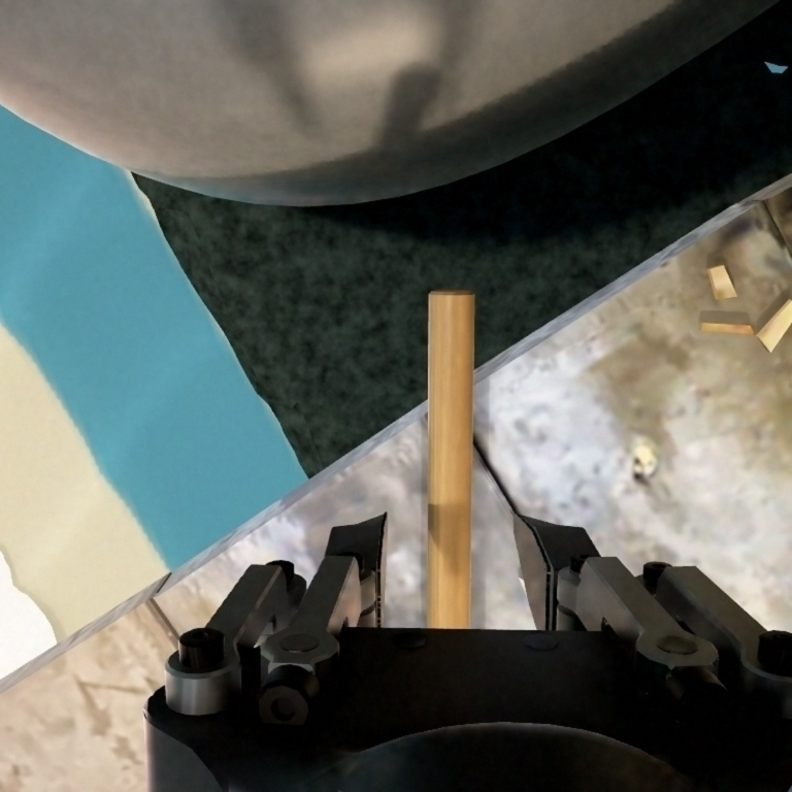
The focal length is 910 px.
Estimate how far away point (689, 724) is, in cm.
11.5
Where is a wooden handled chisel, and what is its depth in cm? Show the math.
Location: (454, 463)
Edges: (428, 459), (472, 459)
Size in the image = 472 - 428 = 44 px
True size ≈ 1.2 cm
Distance = focal length × true size / size in the image = 910 × 1.2 / 44 = 24.8 cm
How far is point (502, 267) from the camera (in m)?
0.509
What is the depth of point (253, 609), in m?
0.137
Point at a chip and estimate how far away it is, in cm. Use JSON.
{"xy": [722, 291], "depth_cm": 24.6}
